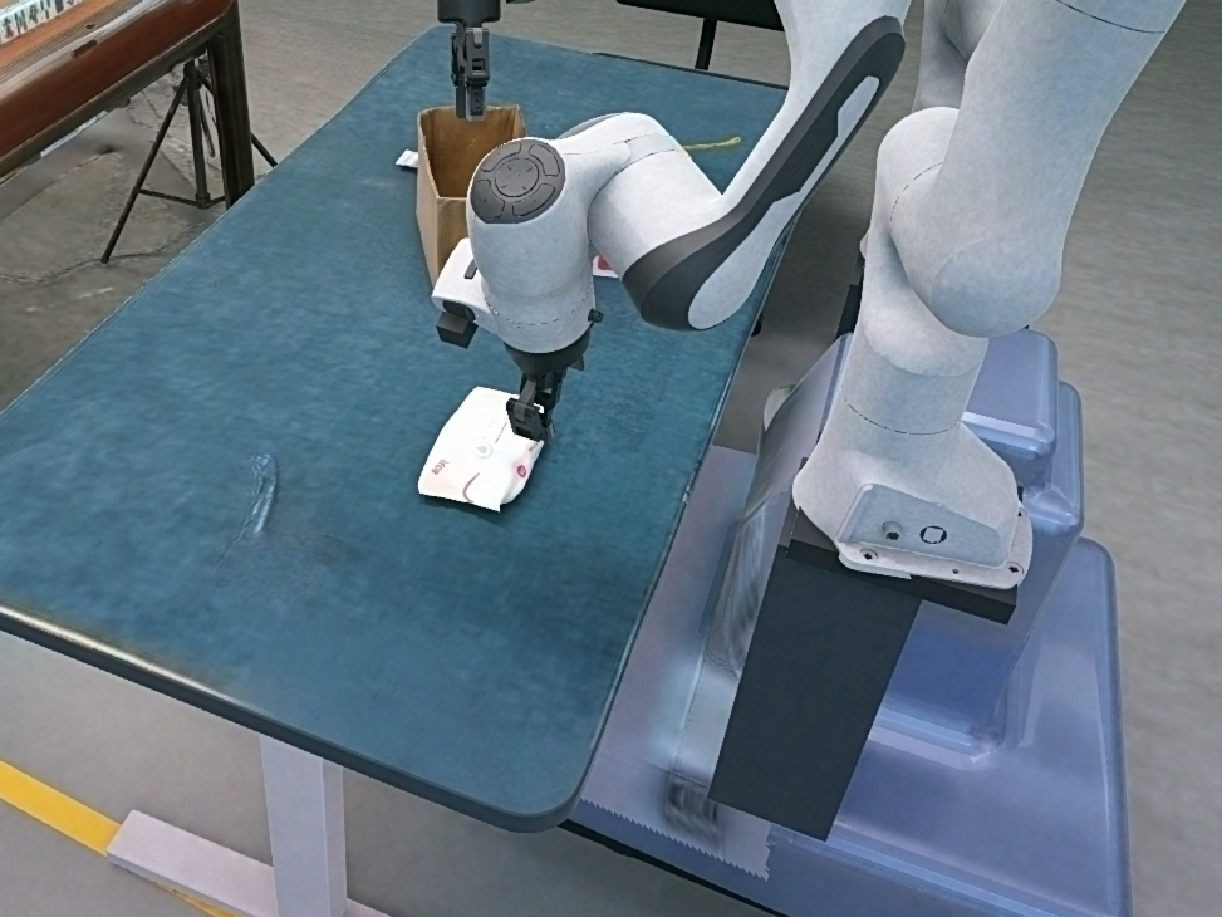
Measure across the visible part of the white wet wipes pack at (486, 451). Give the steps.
Actual size ≈ 10.5 cm
Edges: (440, 431), (531, 471)
Apparent size = √((531 − 440)² + (471 − 431)²) = 99 px
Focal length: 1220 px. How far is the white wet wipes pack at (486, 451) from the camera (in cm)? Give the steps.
Depth = focal length × actual size / apparent size = 1220 × 10.5 / 99 = 129.4 cm
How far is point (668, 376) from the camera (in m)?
1.400
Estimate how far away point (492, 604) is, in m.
1.124
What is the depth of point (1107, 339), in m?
2.745
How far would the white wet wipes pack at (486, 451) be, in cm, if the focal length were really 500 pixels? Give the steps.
Depth = focal length × actual size / apparent size = 500 × 10.5 / 99 = 53.0 cm
